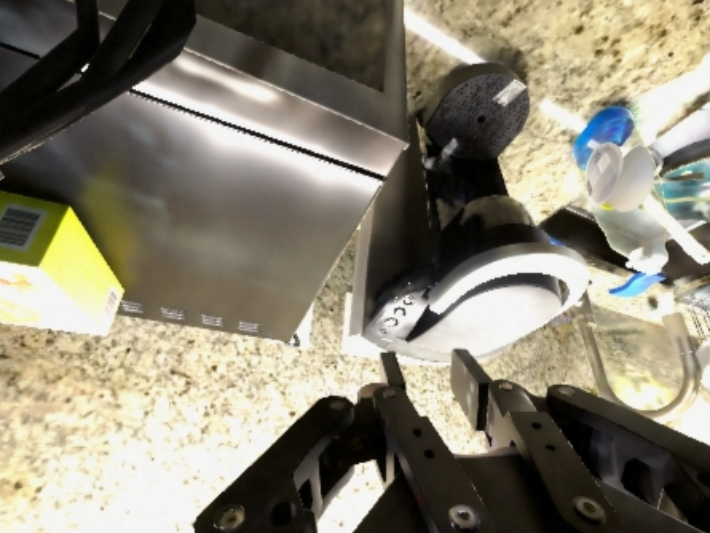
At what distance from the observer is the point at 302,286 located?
13.07 inches

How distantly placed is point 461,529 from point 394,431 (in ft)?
0.11

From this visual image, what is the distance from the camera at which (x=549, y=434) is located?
8.4 centimetres

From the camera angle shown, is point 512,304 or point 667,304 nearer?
point 512,304

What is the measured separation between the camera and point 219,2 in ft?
0.63

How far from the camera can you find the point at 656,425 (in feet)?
0.29

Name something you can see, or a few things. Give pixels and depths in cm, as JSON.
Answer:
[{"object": "dish soap bottle", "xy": [619, 181], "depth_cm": 42.4}, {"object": "coffee maker", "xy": [465, 278], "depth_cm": 29.6}]

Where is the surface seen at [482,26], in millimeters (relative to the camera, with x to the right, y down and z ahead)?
(145, -264, 412)

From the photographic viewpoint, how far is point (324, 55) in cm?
20.5

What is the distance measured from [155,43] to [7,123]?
35 millimetres

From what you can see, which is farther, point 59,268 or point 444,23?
point 444,23

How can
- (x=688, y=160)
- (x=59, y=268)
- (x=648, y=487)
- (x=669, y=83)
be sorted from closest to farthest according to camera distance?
(x=648, y=487) < (x=59, y=268) < (x=669, y=83) < (x=688, y=160)

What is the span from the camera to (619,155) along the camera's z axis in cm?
43.2

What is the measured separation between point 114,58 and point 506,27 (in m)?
0.45

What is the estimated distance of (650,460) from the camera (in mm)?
83

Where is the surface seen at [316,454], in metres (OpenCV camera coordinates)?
(-0.010, 0.052, 0.092)

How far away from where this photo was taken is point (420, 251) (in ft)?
1.18

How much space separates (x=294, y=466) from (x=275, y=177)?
0.574 feet
